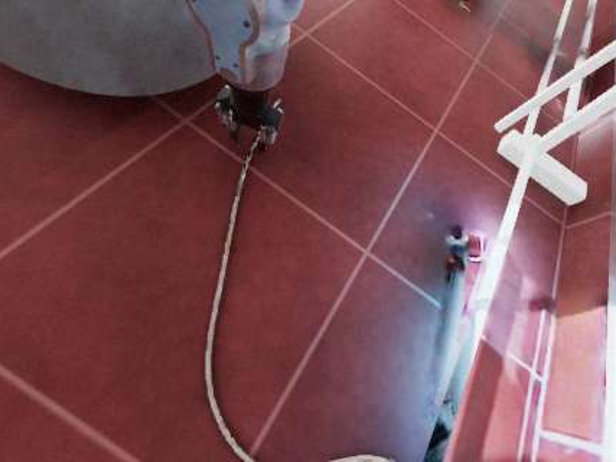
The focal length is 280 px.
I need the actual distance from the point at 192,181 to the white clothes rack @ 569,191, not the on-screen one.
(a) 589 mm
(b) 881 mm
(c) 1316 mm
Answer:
(b)
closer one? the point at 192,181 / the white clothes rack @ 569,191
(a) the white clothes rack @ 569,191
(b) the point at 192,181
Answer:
(b)
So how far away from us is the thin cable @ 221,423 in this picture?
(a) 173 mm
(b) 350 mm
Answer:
(b)
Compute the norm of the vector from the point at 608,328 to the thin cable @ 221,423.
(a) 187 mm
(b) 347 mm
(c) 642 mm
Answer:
(c)
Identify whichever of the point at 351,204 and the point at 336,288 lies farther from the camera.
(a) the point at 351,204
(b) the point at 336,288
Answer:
(a)
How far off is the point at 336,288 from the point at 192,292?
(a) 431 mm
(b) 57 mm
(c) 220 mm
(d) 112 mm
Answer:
(c)
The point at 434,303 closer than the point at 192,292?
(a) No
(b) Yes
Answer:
(a)
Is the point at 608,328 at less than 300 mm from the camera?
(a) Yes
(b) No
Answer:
(b)
